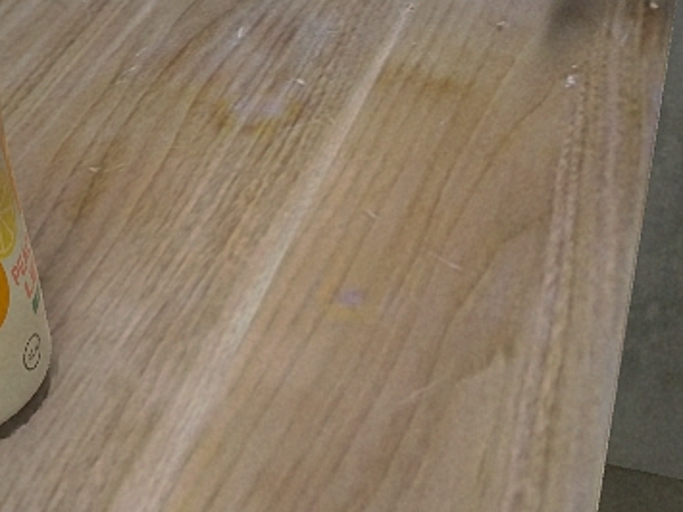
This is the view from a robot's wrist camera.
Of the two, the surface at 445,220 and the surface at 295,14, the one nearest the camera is the surface at 445,220.
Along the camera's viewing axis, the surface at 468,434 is 13.3 inches out.
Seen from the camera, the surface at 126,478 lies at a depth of 12.8 inches.
